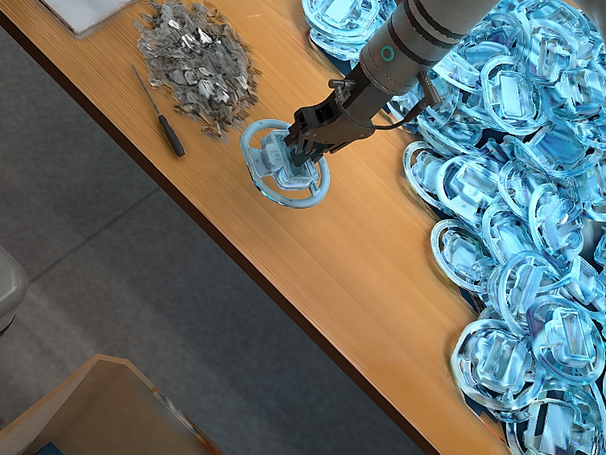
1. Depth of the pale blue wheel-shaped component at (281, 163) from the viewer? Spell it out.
Seventy centimetres
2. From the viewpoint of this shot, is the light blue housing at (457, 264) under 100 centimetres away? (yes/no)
Yes
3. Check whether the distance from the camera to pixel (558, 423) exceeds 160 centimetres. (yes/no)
No
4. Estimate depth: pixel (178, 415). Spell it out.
Ninety-two centimetres
